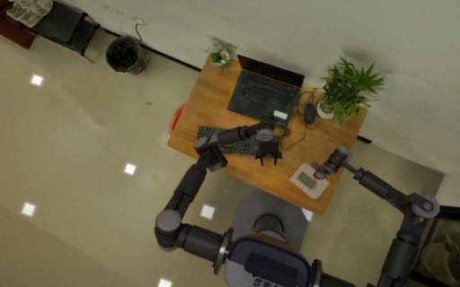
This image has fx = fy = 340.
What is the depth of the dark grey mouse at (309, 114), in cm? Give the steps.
Actual size ≈ 11.2 cm
Opposite edges: (309, 103), (309, 124)
Apparent size = 124 - 103 = 21 px
Distance from the camera = focal length × actual size / apparent size = 340 × 11.2 / 21 = 181.3 cm
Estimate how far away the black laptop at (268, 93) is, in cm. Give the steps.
Actual size ≈ 33.2 cm
Opposite edges: (236, 83), (295, 103)
Apparent size = √((295 - 236)² + (103 - 83)²) = 62 px
Distance from the camera = focal length × actual size / apparent size = 340 × 33.2 / 62 = 182.1 cm
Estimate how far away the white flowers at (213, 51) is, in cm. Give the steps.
Actual size ≈ 13.6 cm
Opposite edges: (205, 47), (229, 60)
Apparent size = √((229 - 205)² + (60 - 47)²) = 27 px
Distance from the camera = focal length × actual size / apparent size = 340 × 13.6 / 27 = 171.3 cm
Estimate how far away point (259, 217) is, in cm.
240.1
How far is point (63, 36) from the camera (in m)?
2.395
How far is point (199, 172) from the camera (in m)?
1.369
